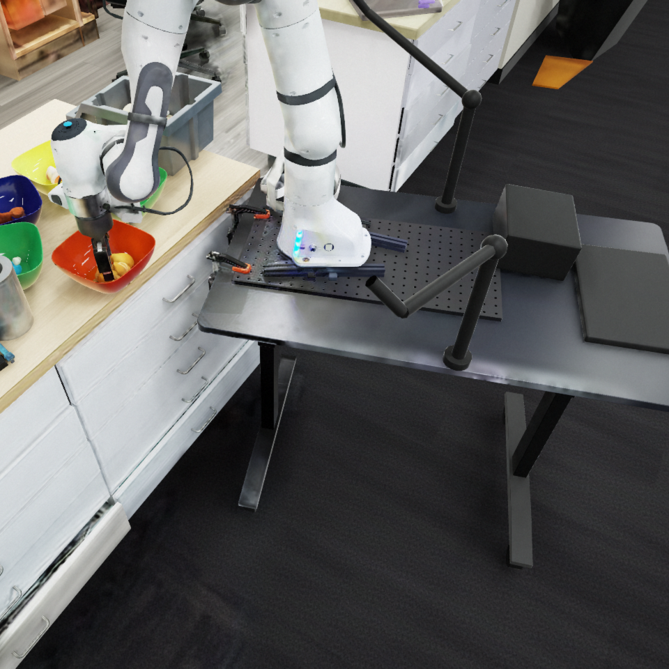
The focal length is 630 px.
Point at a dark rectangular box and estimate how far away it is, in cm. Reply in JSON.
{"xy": [539, 247], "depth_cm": 140.0}
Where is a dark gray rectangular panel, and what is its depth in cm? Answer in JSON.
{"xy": [611, 304], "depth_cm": 136.7}
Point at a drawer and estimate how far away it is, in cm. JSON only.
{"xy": [58, 489], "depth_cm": 152.7}
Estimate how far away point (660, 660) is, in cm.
168.6
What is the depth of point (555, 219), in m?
1.44
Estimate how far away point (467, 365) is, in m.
1.27
